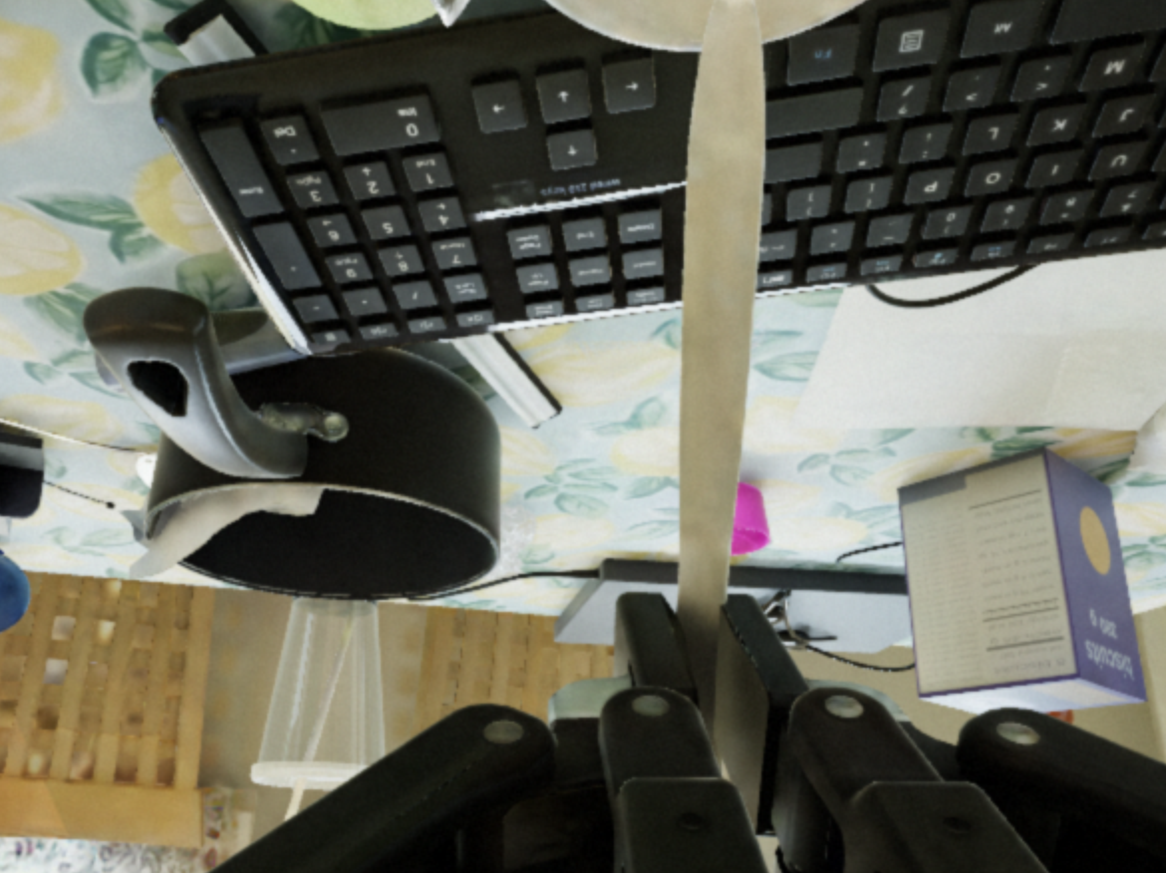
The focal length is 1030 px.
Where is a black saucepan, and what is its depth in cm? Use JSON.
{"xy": [369, 525], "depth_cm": 64.3}
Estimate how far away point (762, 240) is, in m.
0.354
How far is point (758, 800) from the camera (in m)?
0.137
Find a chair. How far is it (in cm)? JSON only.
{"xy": [150, 804], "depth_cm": 152.6}
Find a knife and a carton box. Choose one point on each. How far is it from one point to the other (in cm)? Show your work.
Knife: pixel (718, 272), depth ≈ 15.5 cm
Carton box: pixel (1029, 557), depth ≈ 59.0 cm
Gap in the image plane ≈ 27.8 cm
Depth gap = 59.0 − 15.5 = 43.5 cm
Straight-line distance = √(gap in the image plane² + depth gap²) = √(27.8² + 43.5²) = 51.6 cm
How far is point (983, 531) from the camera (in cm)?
61.5
